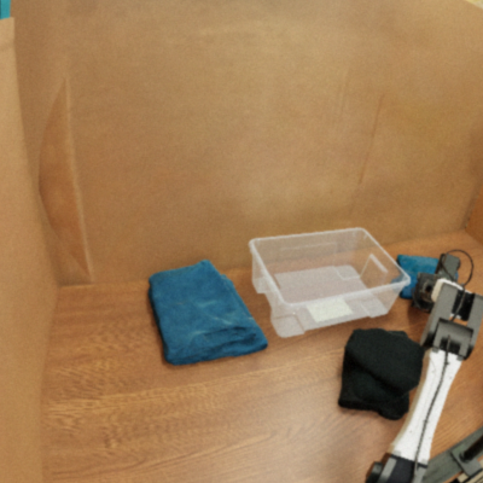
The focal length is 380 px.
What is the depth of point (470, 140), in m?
1.297
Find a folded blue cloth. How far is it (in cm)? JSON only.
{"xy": [208, 302], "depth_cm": 91.2}
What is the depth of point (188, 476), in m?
0.551
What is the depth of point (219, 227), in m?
1.025
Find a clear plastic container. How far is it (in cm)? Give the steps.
Location: (333, 283)
Edge pixels: (256, 289), (406, 273)
Size in the image = sqrt((406 - 256)^2 + (289 - 273)^2) = 151 px
Actual size: about 42.2 cm
Depth = focal length * actual size / size in the image = 380 * 42.2 / 151 = 106.2 cm
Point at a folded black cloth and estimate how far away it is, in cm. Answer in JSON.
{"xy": [370, 389], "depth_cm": 71.8}
